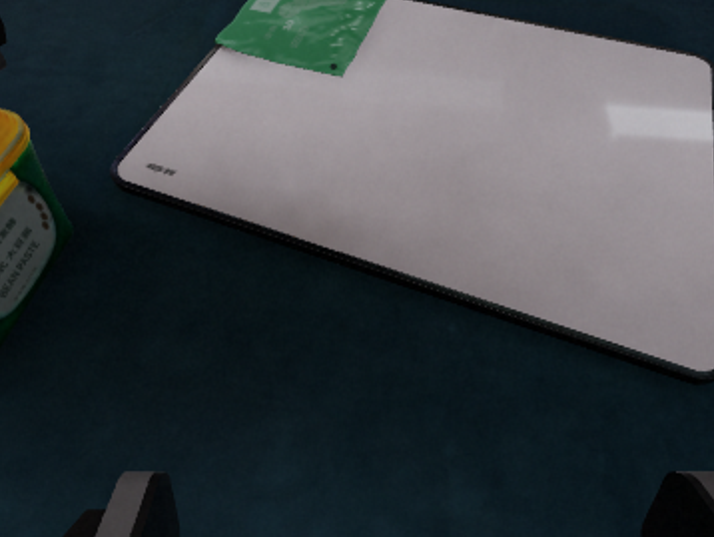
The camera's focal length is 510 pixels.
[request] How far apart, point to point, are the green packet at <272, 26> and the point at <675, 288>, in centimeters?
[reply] 26.7 cm
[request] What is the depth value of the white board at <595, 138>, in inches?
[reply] 11.1 in
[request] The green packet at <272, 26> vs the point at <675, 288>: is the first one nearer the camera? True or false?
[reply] false
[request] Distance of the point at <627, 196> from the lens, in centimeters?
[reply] 26.0 cm
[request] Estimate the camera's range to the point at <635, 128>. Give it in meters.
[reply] 0.287 m
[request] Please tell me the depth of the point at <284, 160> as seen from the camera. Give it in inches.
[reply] 10.4 in
